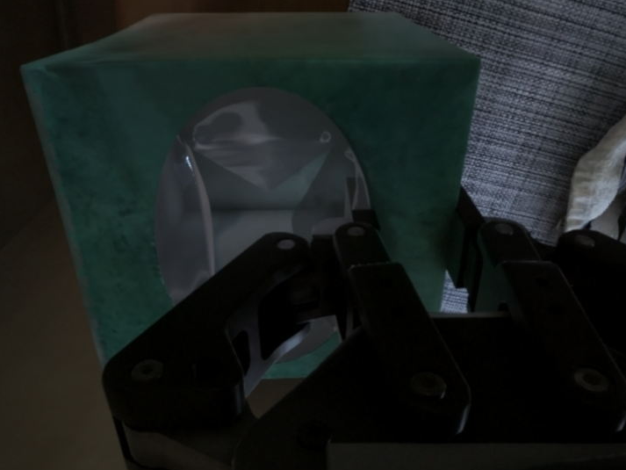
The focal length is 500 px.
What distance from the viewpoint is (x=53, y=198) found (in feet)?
2.72

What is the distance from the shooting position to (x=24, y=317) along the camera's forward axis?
0.57 metres

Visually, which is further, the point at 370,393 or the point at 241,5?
the point at 241,5

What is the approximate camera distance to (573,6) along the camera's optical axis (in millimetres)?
297

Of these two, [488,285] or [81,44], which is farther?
[81,44]

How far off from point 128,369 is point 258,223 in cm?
19.0

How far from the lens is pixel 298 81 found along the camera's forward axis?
0.12 metres

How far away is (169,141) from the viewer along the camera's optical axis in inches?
5.17

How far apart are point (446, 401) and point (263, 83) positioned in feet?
0.29

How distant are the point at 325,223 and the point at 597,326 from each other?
0.08 meters

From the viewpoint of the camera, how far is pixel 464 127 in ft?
0.43

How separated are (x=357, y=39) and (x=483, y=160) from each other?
0.709 feet

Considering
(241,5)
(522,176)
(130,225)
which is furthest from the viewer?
(522,176)

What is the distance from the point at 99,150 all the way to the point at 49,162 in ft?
0.05

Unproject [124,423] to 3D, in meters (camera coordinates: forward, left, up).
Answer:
(0.086, 0.032, -0.032)

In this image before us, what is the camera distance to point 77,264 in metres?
0.15

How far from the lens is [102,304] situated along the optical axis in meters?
0.16

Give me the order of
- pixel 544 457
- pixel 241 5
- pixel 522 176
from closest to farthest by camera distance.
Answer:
pixel 544 457 → pixel 241 5 → pixel 522 176

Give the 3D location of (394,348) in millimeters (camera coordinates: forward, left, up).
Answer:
(83, -14, -19)

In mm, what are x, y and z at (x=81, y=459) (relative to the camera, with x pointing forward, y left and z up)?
(424, 195, -189)

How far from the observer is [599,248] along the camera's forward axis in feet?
0.39

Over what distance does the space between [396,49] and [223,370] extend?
0.10m

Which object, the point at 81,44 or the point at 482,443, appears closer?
the point at 482,443
